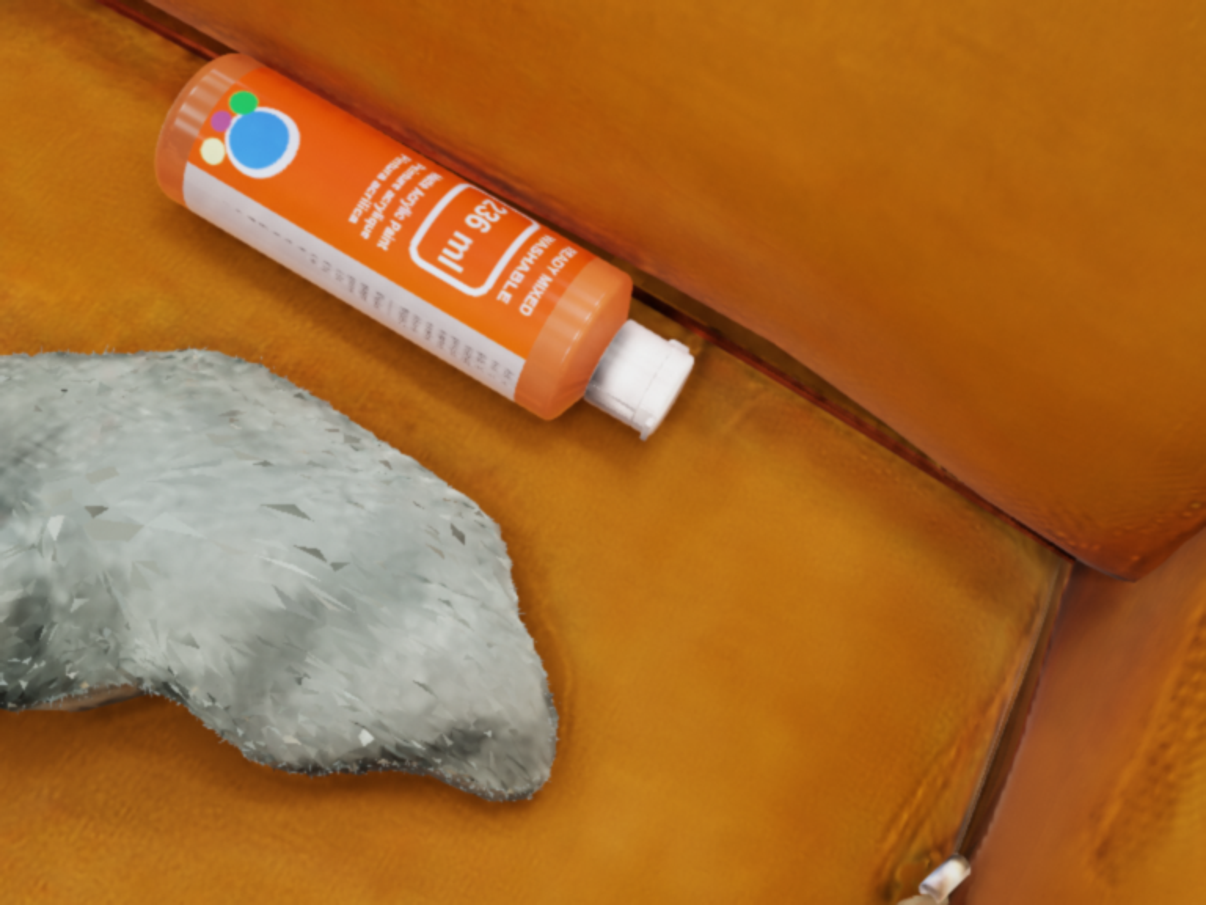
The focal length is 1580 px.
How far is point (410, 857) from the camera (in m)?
0.41
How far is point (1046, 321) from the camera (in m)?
0.38
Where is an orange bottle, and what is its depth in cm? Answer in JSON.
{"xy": [523, 348], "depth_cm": 43.5}
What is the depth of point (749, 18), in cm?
36.5
